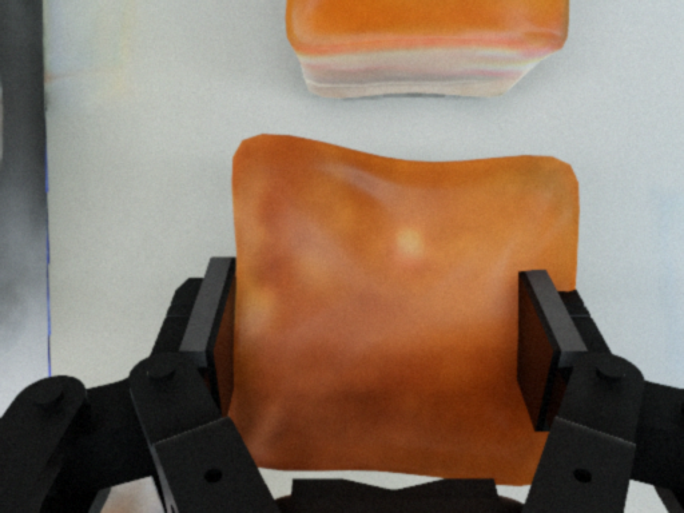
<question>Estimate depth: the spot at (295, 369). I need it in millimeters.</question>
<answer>About 146 mm.</answer>
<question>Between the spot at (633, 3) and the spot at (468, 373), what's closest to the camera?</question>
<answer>The spot at (468, 373).</answer>
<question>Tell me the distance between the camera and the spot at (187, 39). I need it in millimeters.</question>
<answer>About 239 mm.</answer>
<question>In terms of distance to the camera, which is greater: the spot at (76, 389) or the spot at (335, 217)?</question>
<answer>The spot at (335, 217).</answer>
